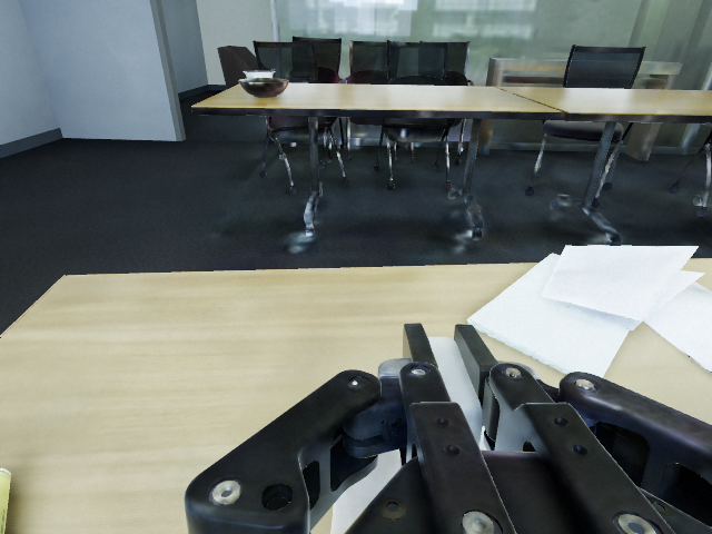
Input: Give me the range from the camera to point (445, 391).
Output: Approximately 112 millimeters
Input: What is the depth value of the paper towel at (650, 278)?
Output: Approximately 396 millimeters
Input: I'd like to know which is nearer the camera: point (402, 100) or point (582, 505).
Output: Point (582, 505)
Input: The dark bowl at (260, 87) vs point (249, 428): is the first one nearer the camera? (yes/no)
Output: No
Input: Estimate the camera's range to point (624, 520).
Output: Approximately 68 millimeters
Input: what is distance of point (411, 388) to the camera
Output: Approximately 113 millimeters
